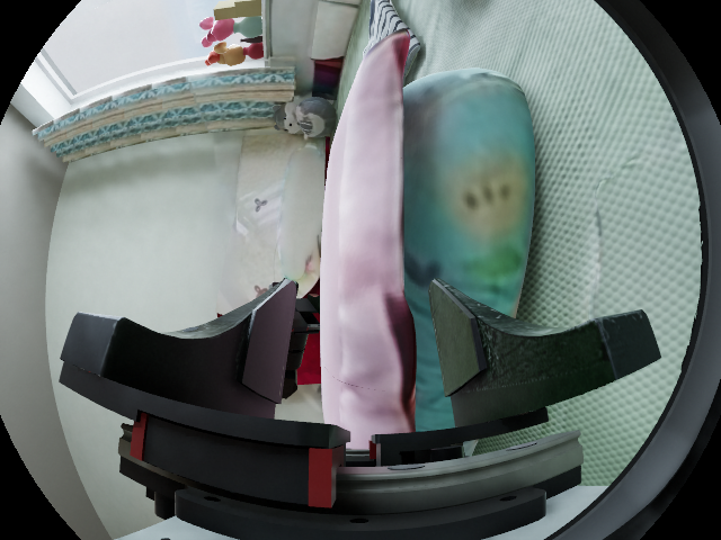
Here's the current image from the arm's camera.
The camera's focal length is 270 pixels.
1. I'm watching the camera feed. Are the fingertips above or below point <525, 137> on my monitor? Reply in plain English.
In the shot, the fingertips are below point <525, 137>.
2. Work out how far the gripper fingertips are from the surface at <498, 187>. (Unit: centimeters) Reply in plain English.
Measured from the fingertips, the surface at <498, 187> is 12cm away.
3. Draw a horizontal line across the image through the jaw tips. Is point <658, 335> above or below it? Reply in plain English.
Point <658, 335> appears below the jaw tips in the image.
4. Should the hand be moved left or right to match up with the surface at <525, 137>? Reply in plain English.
Relative to the end effector, the surface at <525, 137> falls on the right.
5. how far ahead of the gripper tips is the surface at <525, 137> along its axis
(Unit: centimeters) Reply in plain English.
Only counting the approach direction, the surface at <525, 137> is forward of the fingertip plane by 10cm.
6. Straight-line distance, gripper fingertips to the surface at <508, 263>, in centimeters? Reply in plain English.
Straight-line range from the fingertips to the surface at <508, 263>: 12cm.
